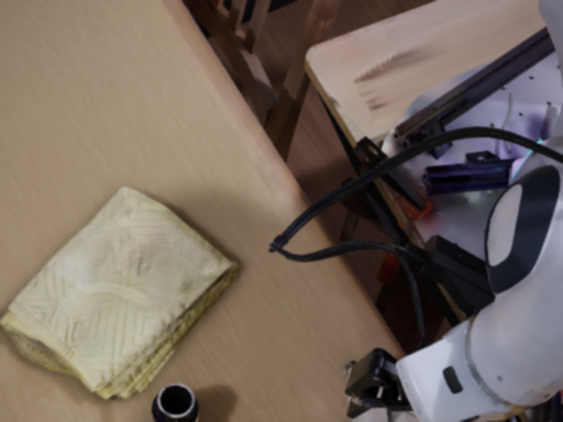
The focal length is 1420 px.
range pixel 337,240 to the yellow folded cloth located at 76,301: 104 cm
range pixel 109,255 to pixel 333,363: 26 cm
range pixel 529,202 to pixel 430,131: 55 cm
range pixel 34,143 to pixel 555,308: 77 cm
